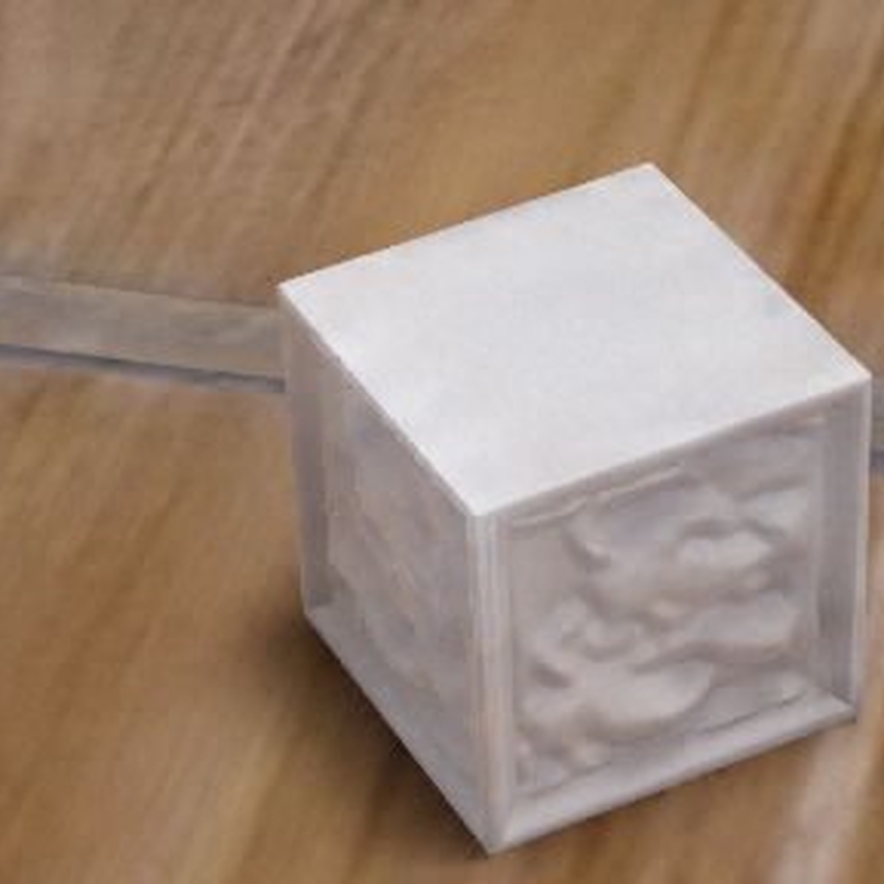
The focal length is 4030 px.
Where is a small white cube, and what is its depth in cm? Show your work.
Position in the image: (682, 566)
Opposite edges: (494, 215), (683, 782)
Apparent size = sqrt((683 - 494)^2 + (782 - 215)^2) = 598 px
Actual size: about 7.3 cm
Depth = focal length * actual size / apparent size = 4030 * 7.3 / 598 = 49.2 cm
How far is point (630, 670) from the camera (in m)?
0.48
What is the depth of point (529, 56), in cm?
62.6
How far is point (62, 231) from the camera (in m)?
0.60
